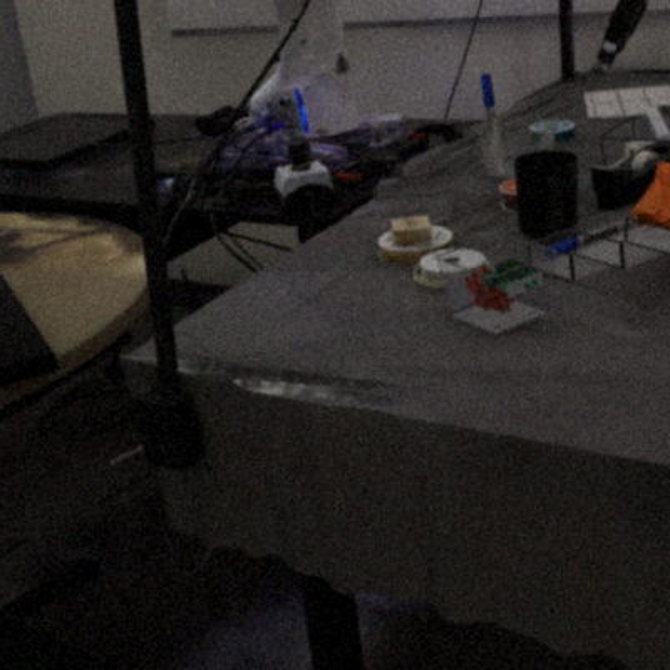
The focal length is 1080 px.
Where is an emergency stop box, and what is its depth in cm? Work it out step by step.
Location: (295, 195)
Endpoints: (274, 177), (326, 167)
Size in the image = √((326 − 274)² + (177 − 167)²) = 53 px
Real size ≈ 8.3 cm
Depth = focal length × real size ÷ size in the image = 1080 × 8.3 ÷ 53 = 169.1 cm
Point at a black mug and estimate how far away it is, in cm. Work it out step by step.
Location: (558, 193)
Endpoints: (516, 195), (577, 195)
Size in the image = 577 − 516 = 61 px
Real size ≈ 7.8 cm
Depth = focal length × real size ÷ size in the image = 1080 × 7.8 ÷ 61 = 138.1 cm
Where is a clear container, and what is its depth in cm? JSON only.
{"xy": [627, 247], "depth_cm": 119.9}
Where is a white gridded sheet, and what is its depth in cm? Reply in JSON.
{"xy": [620, 108], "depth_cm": 202.7}
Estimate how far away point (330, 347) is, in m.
1.213
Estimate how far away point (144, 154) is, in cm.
111.1
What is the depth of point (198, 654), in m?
1.864
